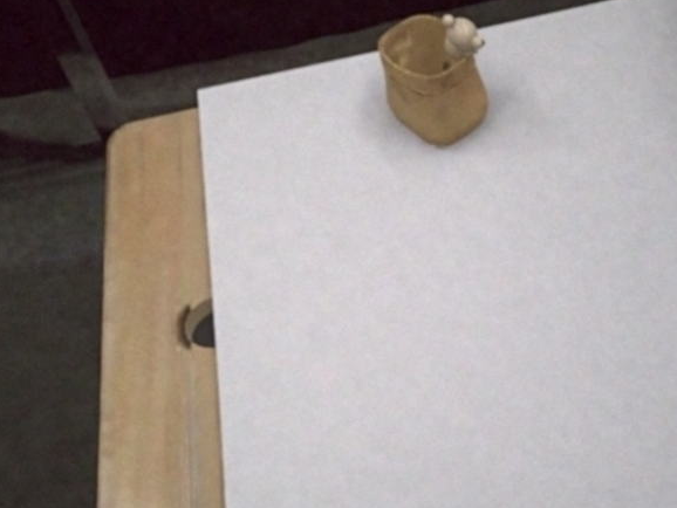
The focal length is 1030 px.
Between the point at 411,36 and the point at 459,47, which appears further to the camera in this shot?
the point at 411,36

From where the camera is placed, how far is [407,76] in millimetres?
808

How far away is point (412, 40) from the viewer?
856mm

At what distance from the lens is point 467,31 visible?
0.789m

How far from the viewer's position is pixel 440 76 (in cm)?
79.6

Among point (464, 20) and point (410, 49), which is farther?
point (410, 49)

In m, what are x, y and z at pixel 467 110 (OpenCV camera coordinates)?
(0.105, -0.116, 0.834)

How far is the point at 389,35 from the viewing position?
837 millimetres

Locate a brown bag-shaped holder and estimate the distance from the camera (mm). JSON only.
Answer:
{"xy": [415, 82], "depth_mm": 807}

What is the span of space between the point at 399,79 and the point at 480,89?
0.068m

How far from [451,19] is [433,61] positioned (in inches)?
3.46

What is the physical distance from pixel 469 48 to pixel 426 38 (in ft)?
0.212

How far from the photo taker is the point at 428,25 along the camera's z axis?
33.31 inches

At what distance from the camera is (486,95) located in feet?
2.769

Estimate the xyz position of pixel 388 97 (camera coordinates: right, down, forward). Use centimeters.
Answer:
(4.2, -13.2, 86.5)

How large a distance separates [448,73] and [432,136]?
62mm

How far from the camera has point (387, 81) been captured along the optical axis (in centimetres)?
84.9
